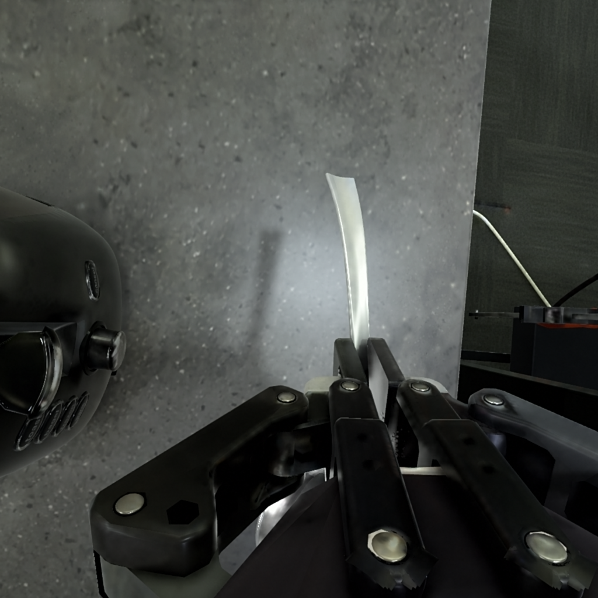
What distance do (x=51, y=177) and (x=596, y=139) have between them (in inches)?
67.54

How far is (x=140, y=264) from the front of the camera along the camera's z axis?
0.301 metres

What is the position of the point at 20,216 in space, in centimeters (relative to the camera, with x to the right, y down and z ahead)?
(-12.1, -3.6, 18.9)

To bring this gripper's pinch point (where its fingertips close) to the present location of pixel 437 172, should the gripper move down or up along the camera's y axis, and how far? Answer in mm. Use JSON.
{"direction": "up", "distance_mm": 122}

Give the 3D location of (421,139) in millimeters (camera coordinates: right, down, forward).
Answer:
(95, -123, 336)

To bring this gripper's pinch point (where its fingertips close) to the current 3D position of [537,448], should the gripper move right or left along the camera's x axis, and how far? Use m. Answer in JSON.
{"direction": "right", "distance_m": 0.040}

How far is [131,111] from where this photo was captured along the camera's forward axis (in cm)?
30.3

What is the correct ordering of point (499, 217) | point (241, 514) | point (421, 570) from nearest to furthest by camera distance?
point (421, 570)
point (241, 514)
point (499, 217)

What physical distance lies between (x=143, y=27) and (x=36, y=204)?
0.552ft

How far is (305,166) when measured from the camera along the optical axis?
0.321 meters

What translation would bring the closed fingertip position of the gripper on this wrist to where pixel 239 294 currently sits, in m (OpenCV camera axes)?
(-0.066, -0.028, 0.142)

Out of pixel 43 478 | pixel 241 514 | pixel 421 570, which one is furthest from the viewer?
pixel 43 478

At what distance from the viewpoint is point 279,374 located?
314 mm

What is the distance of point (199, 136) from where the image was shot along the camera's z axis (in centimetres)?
31.0

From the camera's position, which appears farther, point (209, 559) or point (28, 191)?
point (28, 191)

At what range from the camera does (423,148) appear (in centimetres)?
33.6

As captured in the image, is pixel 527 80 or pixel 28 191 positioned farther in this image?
pixel 527 80

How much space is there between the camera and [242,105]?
315 millimetres

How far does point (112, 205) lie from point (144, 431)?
0.514 feet

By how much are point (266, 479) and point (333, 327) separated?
207mm

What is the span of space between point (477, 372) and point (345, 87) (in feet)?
1.707

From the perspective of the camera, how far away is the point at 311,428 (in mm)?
115

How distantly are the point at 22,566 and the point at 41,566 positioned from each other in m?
0.011

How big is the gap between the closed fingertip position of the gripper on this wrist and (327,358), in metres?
0.152

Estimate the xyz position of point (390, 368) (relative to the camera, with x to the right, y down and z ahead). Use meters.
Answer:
(0.029, 0.022, 0.139)

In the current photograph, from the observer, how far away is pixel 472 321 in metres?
1.375

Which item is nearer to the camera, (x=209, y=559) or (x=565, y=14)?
(x=209, y=559)
